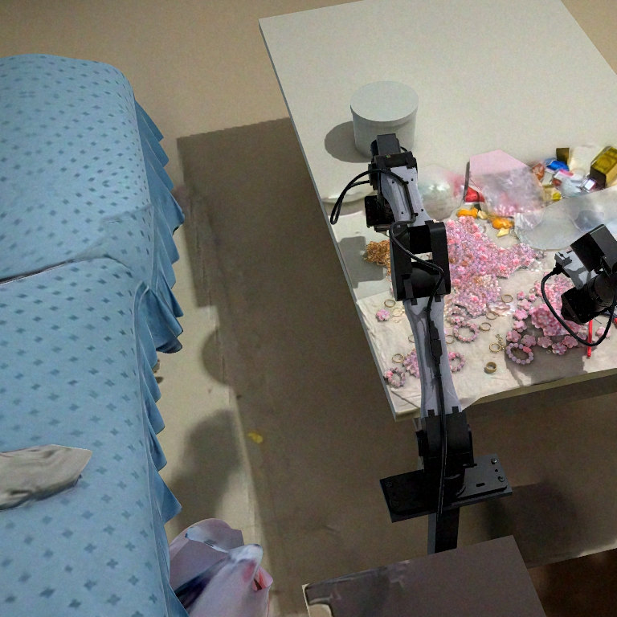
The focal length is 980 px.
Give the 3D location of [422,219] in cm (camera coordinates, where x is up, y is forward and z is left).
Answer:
(14.6, 160.8, -18.7)

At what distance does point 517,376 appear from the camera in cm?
180.7

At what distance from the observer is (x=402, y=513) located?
1626 millimetres

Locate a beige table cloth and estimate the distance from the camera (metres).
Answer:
(510, 375), 1.810 metres

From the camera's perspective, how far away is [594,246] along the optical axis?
5.463 feet

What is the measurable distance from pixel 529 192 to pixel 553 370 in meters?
0.45

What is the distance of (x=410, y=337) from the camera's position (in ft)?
6.20

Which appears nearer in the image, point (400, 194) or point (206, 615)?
point (400, 194)

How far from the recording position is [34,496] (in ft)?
5.70

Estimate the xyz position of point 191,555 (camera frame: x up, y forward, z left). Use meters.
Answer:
(-0.504, 1.989, 0.238)

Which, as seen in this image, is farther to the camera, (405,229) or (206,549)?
(206,549)

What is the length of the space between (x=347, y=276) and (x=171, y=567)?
27.66 inches

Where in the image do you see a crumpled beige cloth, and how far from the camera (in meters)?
(32, 484), 1.726 meters

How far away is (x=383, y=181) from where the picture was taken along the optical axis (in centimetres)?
172.4

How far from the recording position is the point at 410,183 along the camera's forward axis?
5.551 ft

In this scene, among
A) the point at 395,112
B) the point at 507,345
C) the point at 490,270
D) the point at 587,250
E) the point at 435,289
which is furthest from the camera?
the point at 395,112

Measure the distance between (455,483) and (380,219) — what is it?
56.6cm

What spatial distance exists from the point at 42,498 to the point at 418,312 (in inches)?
29.65

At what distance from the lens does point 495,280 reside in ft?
6.43
